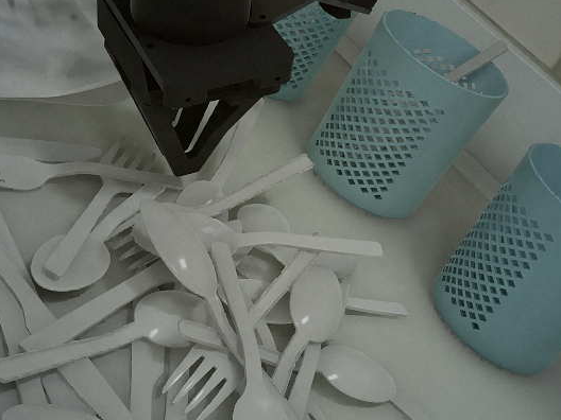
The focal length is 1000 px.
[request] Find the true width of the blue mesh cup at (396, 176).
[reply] 8.5 cm
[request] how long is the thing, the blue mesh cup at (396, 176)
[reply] 13.7 cm
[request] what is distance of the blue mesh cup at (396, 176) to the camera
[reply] 62.5 cm
